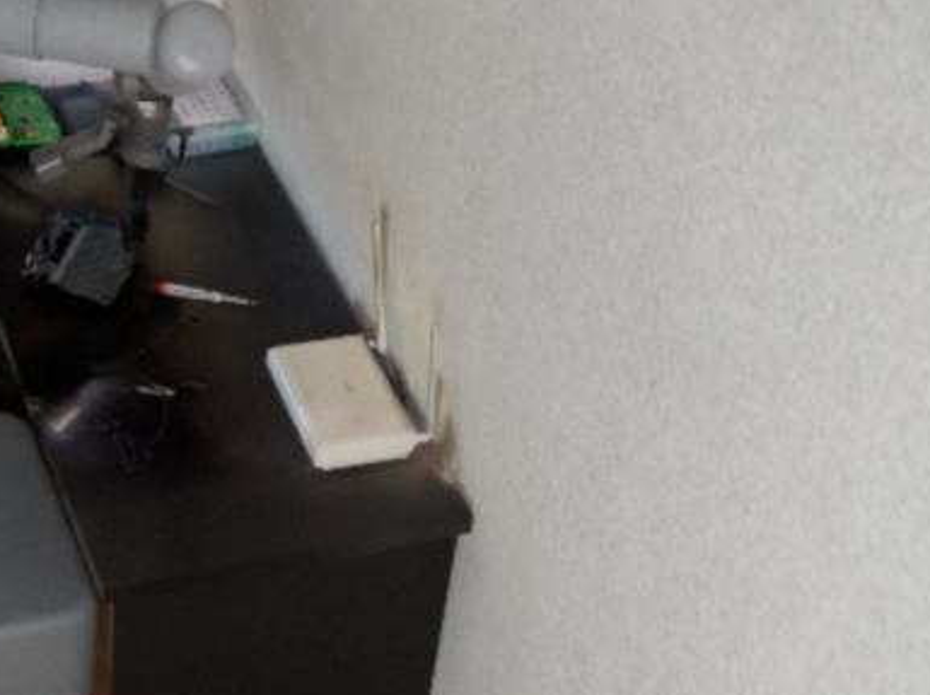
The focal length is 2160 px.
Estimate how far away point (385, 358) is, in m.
2.72
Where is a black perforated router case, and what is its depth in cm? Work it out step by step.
Pixel: (93, 281)
Edge pixels: (38, 238), (125, 277)
Apparent size = √((125 − 38)² + (277 − 238)²) = 95 px
Physical size ≈ 12.4 cm
Distance = focal length × physical size ÷ apparent size = 2160 × 12.4 ÷ 95 = 281.9 cm
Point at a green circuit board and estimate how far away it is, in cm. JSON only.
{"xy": [13, 114], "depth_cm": 306.3}
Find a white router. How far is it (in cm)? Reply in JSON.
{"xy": [344, 425], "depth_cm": 259.2}
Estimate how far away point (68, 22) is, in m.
2.27
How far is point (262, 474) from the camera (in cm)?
257.4
